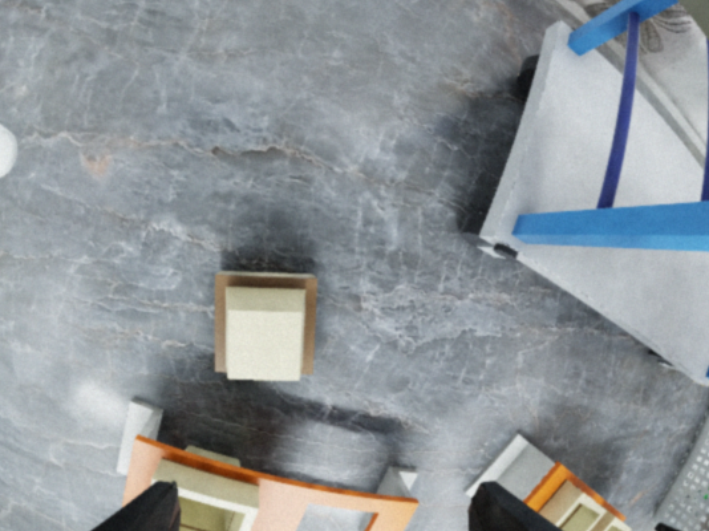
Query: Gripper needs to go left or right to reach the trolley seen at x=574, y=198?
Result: Right
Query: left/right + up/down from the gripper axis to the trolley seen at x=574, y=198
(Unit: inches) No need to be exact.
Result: Right by 5 inches / up by 3 inches
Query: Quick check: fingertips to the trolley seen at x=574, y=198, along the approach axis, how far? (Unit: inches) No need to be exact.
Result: 4 inches
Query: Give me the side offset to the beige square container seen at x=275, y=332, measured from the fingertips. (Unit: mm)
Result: Left by 20 millimeters
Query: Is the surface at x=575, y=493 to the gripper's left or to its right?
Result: Right
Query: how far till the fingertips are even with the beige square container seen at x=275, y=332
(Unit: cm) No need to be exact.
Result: 8 centimeters
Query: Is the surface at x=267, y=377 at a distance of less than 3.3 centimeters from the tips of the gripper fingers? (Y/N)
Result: N
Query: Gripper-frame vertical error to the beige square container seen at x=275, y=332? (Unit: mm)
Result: Up by 14 millimeters
